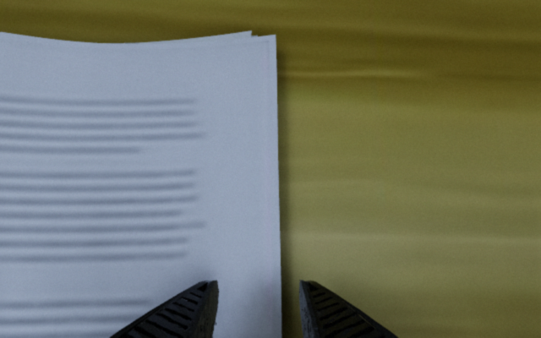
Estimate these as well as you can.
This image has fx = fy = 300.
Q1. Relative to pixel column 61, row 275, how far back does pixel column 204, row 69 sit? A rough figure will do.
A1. 3 cm

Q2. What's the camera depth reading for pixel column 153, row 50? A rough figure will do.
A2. 16 cm

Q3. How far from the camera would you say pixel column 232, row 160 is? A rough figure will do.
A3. 15 cm

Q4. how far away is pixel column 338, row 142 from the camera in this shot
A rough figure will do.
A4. 17 cm

